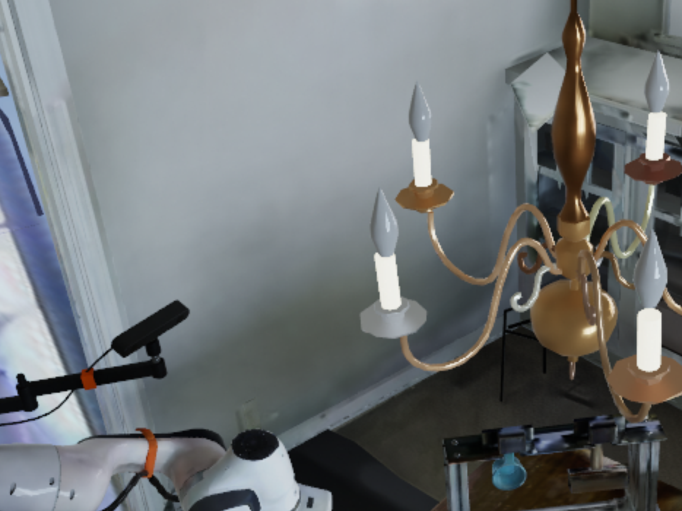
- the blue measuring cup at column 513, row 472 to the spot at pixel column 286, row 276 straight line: 1.5 meters
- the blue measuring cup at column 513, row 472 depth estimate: 2.2 meters
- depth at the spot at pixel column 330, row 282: 3.7 meters
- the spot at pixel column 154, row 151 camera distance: 3.1 meters
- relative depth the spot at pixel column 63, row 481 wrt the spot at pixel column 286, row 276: -2.1 meters
